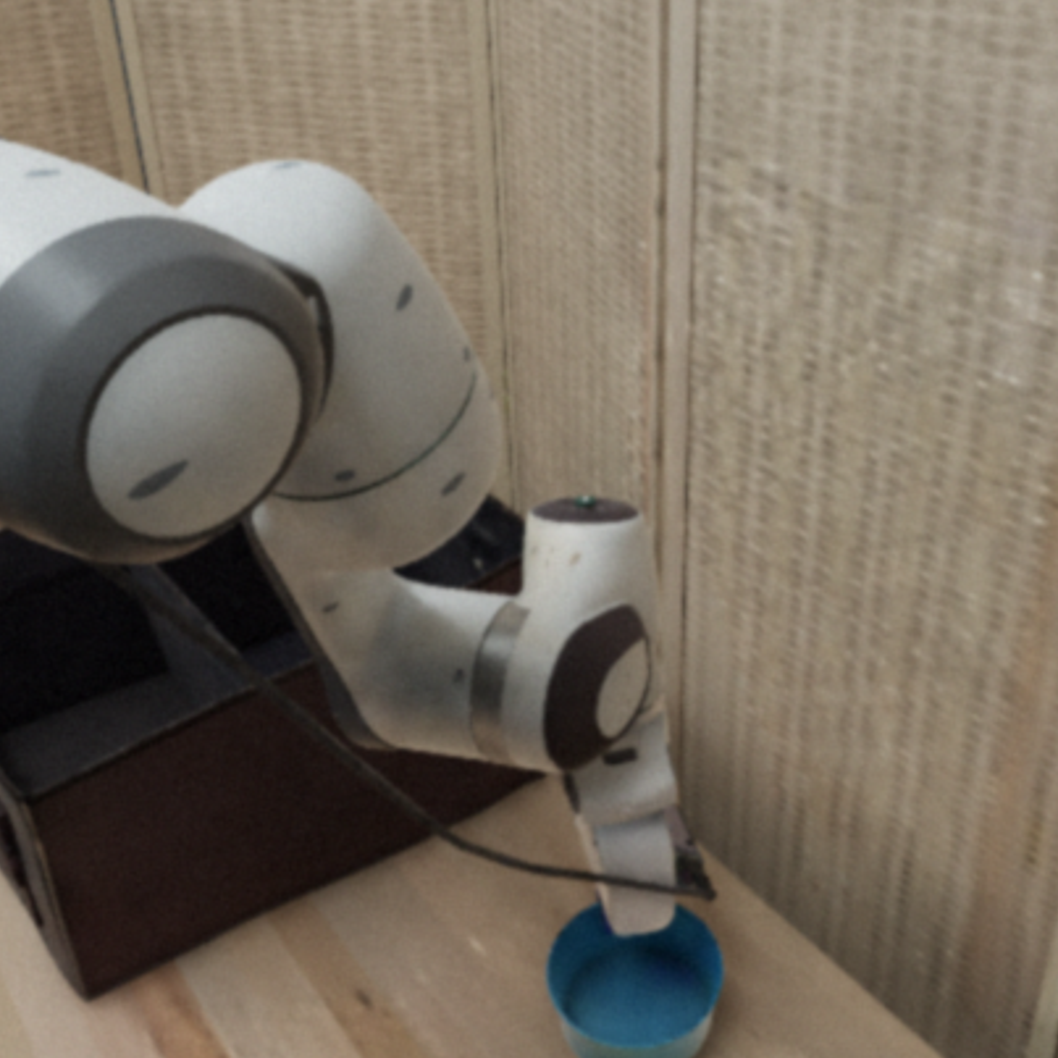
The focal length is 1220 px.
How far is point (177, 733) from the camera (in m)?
0.806
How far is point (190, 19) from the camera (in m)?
1.258
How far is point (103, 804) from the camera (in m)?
0.795
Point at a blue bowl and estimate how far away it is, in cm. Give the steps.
Location: (644, 996)
Edges: (549, 988), (719, 994)
Span in pixels = sqrt((719 - 549)**2 + (994 - 988)**2) = 170 px
True span ~ 11.3 cm
Depth = focal length * true span / span in pixels = 1220 * 11.3 / 170 = 81.1 cm
